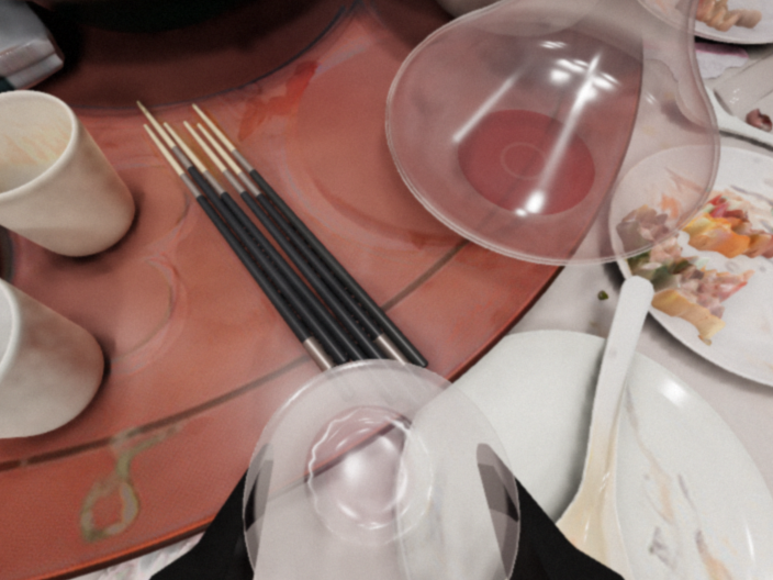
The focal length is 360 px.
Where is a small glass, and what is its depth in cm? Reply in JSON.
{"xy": [361, 492], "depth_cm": 12.3}
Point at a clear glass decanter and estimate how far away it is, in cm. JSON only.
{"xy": [539, 81], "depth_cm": 16.7}
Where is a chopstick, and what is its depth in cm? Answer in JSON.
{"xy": [320, 310], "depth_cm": 21.2}
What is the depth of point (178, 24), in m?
0.297
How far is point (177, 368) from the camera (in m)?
0.207
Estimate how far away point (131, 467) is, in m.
0.188
